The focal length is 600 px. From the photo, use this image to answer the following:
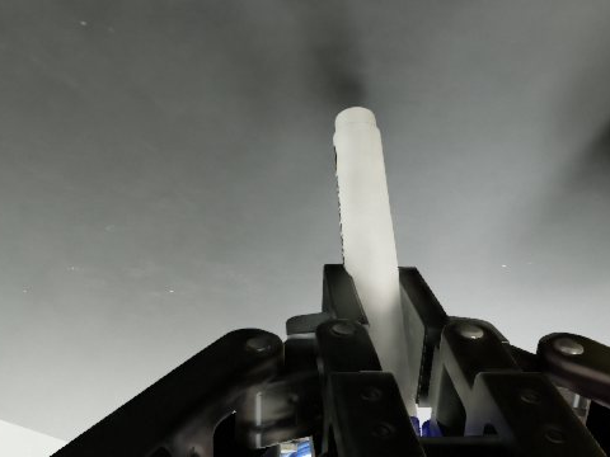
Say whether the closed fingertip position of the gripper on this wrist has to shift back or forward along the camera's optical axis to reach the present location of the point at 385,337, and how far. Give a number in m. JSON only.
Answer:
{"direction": "back", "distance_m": 0.023}

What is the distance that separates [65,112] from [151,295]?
0.535 ft

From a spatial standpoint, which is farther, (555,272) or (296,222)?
(555,272)

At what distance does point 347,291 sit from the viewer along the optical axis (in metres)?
0.15

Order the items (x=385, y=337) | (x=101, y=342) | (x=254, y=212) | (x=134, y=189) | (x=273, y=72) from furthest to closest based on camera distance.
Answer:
(x=101, y=342), (x=254, y=212), (x=134, y=189), (x=273, y=72), (x=385, y=337)

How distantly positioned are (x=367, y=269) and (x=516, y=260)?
0.601 ft

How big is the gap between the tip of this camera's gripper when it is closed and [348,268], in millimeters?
15

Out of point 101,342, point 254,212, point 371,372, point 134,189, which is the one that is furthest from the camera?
point 101,342

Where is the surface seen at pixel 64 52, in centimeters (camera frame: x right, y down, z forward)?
(-7.1, -5.2, 17.3)

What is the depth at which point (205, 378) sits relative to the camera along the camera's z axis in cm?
10.8

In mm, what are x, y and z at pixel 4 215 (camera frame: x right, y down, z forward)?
(-130, -6, 254)

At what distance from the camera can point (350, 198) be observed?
0.17 m

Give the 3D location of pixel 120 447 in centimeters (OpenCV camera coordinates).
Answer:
(-2.8, 3.3, 9.0)

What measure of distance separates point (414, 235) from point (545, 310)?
0.15 metres

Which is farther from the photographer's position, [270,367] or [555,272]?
[555,272]

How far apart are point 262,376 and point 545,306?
0.31m

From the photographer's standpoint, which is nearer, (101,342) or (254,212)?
(254,212)

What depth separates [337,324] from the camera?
0.13m

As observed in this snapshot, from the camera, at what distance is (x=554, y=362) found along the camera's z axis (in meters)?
0.12

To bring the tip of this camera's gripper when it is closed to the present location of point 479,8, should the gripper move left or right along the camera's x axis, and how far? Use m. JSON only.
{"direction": "right", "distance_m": 0.030}

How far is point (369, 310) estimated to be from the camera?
6.12 inches

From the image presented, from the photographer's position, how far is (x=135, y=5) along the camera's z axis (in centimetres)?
16.0

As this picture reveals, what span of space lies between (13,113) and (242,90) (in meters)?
0.08

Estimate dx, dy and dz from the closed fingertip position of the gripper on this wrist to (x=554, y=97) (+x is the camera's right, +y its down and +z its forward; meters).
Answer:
(0.064, -0.063, 0.029)

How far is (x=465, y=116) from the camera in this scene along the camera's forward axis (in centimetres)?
21.0

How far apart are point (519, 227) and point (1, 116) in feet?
0.73

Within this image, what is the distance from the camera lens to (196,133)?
0.21 m
